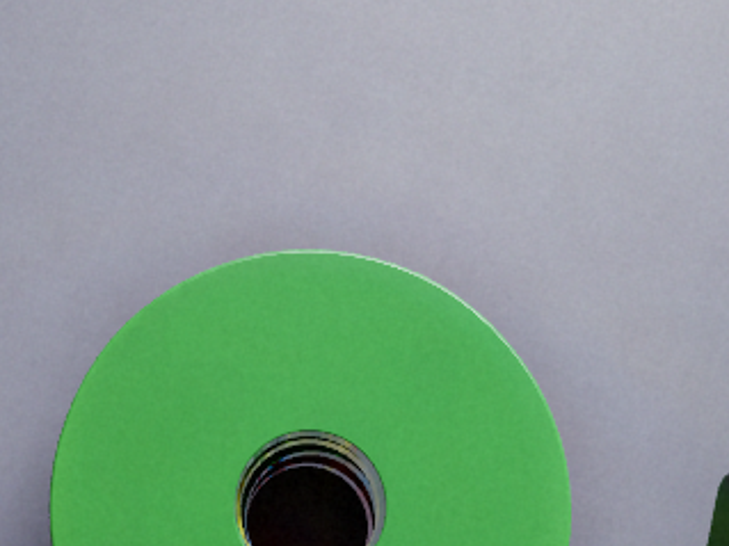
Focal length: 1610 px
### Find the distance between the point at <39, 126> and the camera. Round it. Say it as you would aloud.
seventeen centimetres

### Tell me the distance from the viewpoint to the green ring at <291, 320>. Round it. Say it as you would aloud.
fourteen centimetres

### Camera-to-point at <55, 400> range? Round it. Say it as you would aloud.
seventeen centimetres

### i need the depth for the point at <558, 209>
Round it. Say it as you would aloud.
eighteen centimetres

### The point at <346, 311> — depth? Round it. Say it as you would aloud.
fourteen centimetres

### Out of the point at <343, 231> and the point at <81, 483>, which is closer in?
the point at <81, 483>

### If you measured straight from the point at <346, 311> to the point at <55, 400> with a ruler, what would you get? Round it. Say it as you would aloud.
five centimetres

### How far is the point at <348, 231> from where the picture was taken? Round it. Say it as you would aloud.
seventeen centimetres

